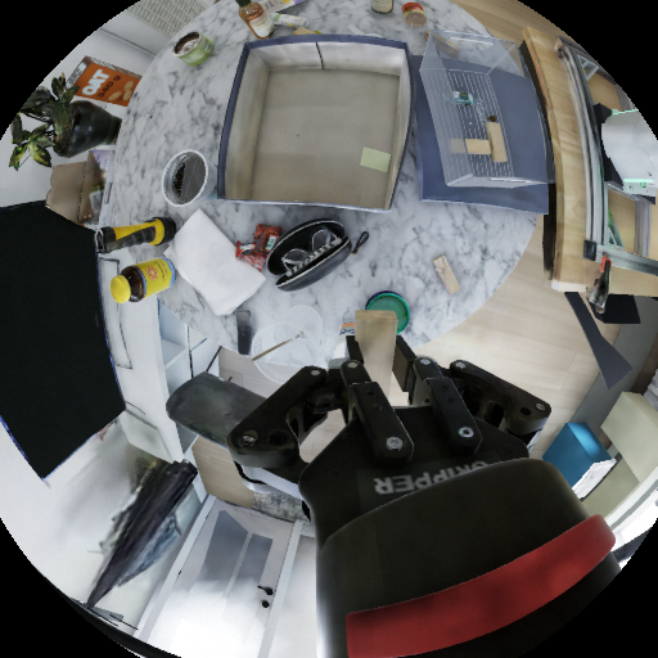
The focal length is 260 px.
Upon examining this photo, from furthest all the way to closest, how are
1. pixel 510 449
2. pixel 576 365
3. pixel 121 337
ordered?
pixel 576 365
pixel 121 337
pixel 510 449

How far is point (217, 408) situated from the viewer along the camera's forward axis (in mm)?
820

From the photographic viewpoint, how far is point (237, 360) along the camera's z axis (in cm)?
152.6

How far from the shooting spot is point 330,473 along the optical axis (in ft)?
0.22

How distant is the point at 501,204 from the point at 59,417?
4.745 ft

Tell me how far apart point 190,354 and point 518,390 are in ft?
4.11

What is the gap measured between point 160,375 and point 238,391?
0.33 m

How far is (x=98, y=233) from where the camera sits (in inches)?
12.47

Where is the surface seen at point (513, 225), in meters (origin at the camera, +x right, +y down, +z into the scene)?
(0.366, -0.205, 0.400)

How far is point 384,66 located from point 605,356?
114.5 cm

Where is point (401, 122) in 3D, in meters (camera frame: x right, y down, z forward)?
(0.119, -0.339, 0.325)

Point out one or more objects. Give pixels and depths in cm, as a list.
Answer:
- open shoe box [318,88]: 34.8 cm
- white napkin [224,273]: 51.8 cm
- potted plant [111,135]: 45.5 cm
- clear plastic container [505,97]: 24.9 cm

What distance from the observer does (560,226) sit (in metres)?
0.34

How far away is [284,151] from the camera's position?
0.41m

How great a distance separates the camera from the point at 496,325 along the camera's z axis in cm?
121.4

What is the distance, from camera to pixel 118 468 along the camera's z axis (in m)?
1.09

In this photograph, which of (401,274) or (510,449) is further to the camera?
(401,274)

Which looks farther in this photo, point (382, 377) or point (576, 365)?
point (576, 365)
